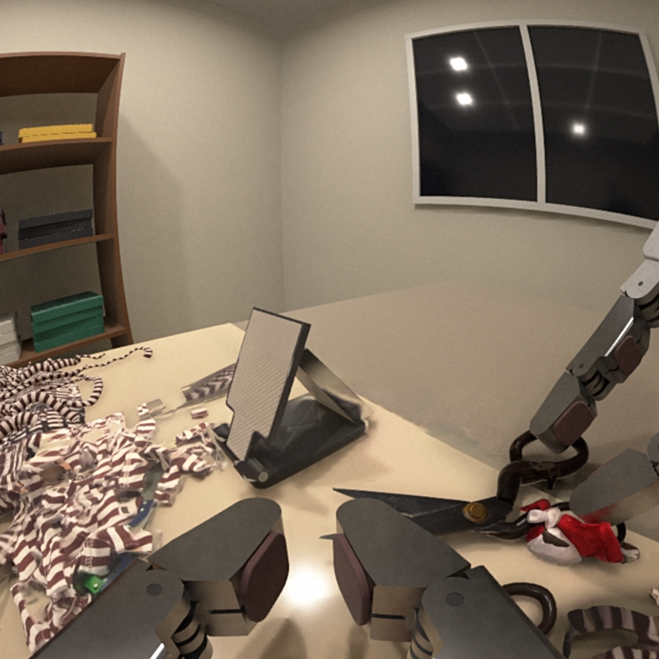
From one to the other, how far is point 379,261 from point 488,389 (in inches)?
67.79

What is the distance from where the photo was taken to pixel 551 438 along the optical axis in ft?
0.600

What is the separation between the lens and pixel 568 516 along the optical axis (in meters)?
0.128

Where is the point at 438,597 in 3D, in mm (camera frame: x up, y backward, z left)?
(-69, -60, -28)

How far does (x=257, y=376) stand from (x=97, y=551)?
6.17 inches

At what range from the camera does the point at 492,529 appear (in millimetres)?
146

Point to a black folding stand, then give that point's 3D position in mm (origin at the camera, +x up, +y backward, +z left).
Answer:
[262,373], at (-30, -214, 45)

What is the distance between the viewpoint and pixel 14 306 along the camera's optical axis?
103.4 centimetres

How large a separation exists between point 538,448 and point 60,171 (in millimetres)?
1952

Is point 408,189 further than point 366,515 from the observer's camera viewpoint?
Yes

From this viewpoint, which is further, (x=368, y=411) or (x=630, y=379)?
(x=630, y=379)

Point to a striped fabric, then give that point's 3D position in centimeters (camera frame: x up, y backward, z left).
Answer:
(224, 377), at (-5.6, -36.3, 12.3)

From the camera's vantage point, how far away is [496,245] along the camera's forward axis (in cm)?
151.2

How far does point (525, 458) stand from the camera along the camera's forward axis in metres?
0.218

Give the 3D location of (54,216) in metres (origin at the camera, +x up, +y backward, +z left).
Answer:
(0.447, -0.903, 1.088)

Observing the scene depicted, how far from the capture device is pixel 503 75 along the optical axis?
116.2 centimetres

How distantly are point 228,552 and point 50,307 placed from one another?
1.494m

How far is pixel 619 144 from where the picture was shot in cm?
92.5

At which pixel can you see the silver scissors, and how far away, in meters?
(519, 590), 0.106 meters
